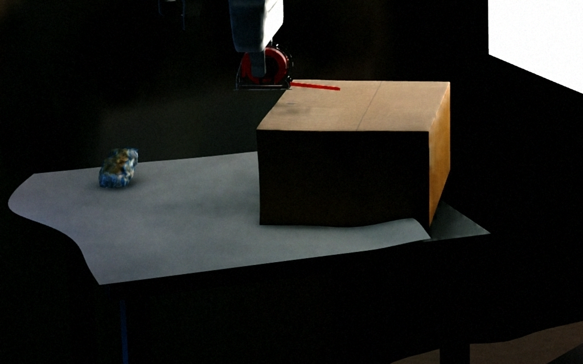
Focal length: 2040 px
(1) Give the depth of the cardboard box at (358, 157) relative to the camera.
A. 1.2m
B. 2.5m
Solution: B.
(2) Looking at this photo, is the surface at (151, 163) or the surface at (103, 269) farther from where the picture was taken?
A. the surface at (151, 163)
B. the surface at (103, 269)
Solution: A.
(3) What's the z-distance of the crumpled bag at (114, 174) from the camera?
A. 4.1m
B. 2.8m
Solution: B.
(4) Say the depth of the surface at (186, 207).
A. 1.5m
B. 0.9m
C. 0.5m
D. 2.7m
Solution: D.
(5) How far is the surface at (369, 155) from me, looking through this camera?
A. 2.5m
B. 1.2m
C. 3.7m
D. 1.7m
Solution: A.
(6) I'd like the distance from the camera to the surface at (209, 187).
A. 5.6m
B. 11.4m
C. 23.2m
D. 2.8m
Solution: D.
(7) I'd like the distance from the camera to the surface at (201, 272).
A. 1.5m
B. 3.9m
C. 2.4m
Solution: C.
